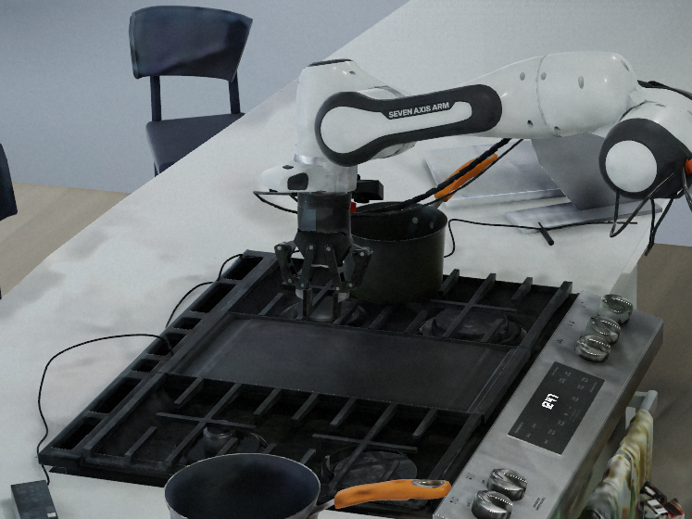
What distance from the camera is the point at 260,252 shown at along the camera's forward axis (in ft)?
12.918

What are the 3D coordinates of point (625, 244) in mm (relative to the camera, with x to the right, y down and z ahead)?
(459, -25, 3966)

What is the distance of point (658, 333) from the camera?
3713 millimetres

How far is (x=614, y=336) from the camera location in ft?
11.888

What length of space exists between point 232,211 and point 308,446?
2.887 ft

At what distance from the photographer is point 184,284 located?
387.7 cm

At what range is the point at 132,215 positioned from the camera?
4174mm

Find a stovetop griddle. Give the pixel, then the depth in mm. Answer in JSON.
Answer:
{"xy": [380, 367], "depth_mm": 3498}

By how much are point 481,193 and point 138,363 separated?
0.851 meters

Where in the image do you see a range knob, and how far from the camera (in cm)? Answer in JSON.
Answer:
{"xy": [623, 308], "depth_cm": 371.1}

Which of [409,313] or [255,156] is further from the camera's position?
[255,156]

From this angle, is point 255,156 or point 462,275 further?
point 255,156

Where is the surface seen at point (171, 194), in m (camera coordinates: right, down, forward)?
(-0.308, -0.115, 4.263)

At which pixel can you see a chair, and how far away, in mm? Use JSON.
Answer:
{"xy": [174, 135], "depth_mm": 5315}

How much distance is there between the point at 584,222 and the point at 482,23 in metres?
1.196

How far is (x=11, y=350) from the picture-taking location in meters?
3.664

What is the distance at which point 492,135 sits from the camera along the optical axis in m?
3.158

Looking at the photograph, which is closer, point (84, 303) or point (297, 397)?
point (297, 397)

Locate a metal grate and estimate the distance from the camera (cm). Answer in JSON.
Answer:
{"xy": [270, 398], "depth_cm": 340.1}

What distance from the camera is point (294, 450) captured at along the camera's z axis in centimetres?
336.2

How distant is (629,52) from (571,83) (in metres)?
1.854
